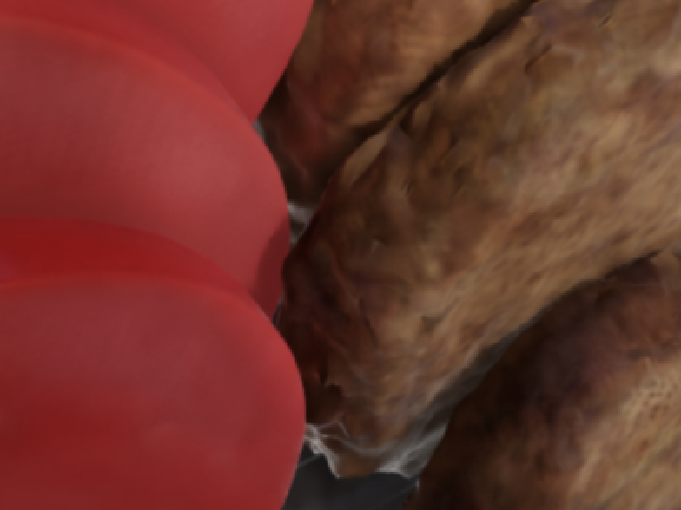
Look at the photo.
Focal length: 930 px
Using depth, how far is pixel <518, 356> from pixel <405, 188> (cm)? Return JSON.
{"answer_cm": 3.1}
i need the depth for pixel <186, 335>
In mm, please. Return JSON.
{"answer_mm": 75}
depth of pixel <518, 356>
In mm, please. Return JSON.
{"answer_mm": 102}
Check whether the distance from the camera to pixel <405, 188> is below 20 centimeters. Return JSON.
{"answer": true}
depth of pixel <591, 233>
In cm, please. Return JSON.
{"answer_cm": 9.6}
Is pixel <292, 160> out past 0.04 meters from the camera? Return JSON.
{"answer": true}
